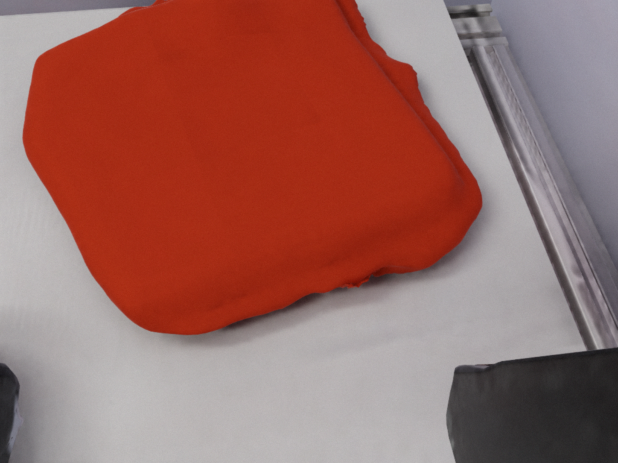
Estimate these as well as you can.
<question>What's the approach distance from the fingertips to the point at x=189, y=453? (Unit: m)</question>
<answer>around 0.155 meters</answer>
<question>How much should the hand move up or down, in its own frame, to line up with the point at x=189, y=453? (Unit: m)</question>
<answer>0.193 meters down</answer>
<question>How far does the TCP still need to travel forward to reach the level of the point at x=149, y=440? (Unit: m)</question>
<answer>around 0.161 meters</answer>
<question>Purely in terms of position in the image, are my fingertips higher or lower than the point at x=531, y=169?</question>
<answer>lower</answer>
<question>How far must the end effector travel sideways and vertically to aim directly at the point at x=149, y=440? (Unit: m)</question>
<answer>0.073 meters to the left, then 0.190 meters down</answer>
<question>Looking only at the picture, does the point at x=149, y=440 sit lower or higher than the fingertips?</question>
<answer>lower</answer>
